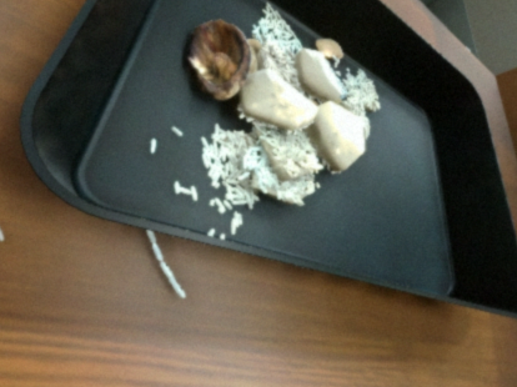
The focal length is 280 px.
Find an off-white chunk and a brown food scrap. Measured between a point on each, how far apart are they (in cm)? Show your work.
Off-white chunk: pixel (310, 76), depth ~ 16.4 cm
Brown food scrap: pixel (217, 43), depth ~ 15.2 cm
Gap in the image plane ~ 5.3 cm
Depth gap = 16.4 - 15.2 = 1.2 cm
Distance = sqrt(gap in the image plane**2 + depth gap**2) = sqrt(5.3**2 + 1.2**2) = 5.4 cm
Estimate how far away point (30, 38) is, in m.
0.113
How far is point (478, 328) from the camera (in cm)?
21.7
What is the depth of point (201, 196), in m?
0.127
